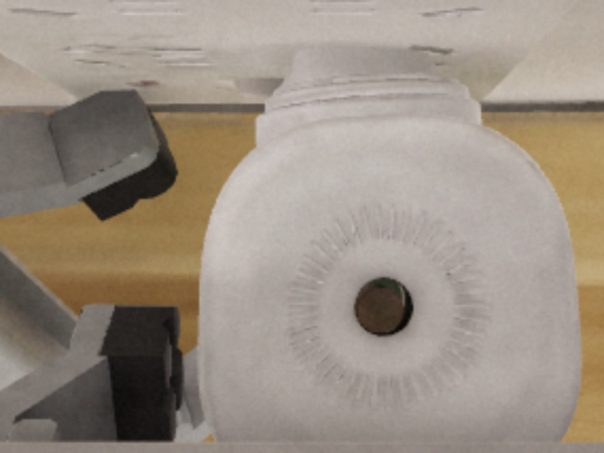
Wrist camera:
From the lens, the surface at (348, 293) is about 17.5 cm away.
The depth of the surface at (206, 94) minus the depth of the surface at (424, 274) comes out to 6.2 cm.
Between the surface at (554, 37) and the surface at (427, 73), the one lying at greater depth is the surface at (554, 37).
